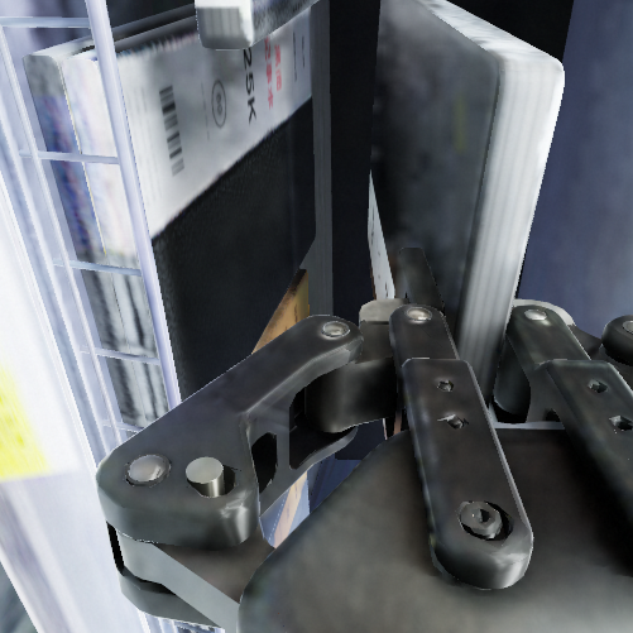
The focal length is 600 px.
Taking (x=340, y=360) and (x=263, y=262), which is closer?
(x=340, y=360)

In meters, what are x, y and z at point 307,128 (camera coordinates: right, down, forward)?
(-0.005, -0.107, 0.341)

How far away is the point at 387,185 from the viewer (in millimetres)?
240

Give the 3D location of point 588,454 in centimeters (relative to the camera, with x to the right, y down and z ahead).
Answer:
(3.9, 2.0, 8.7)

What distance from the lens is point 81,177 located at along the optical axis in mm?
163

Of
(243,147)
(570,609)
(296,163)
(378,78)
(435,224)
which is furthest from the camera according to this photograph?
(296,163)

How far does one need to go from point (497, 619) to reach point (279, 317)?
269mm

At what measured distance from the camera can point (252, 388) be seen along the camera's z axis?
10.3 cm

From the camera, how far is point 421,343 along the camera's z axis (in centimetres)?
11.4

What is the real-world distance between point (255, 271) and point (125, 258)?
10.9 centimetres

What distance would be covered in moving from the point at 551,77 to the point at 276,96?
7.87 inches

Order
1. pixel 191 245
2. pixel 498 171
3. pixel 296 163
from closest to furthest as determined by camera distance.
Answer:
pixel 498 171
pixel 191 245
pixel 296 163

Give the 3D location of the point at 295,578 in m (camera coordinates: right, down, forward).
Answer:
(-0.003, 0.032, 0.073)

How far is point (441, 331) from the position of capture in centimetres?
11.8

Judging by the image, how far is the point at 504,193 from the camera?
109 mm

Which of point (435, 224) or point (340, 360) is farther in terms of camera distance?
point (435, 224)

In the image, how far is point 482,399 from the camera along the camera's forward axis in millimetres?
94

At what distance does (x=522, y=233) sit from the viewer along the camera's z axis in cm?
11.3

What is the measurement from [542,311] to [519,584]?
67 millimetres

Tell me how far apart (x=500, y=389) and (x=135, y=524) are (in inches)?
3.22

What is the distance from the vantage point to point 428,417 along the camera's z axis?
89 millimetres

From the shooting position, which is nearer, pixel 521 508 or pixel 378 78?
pixel 521 508
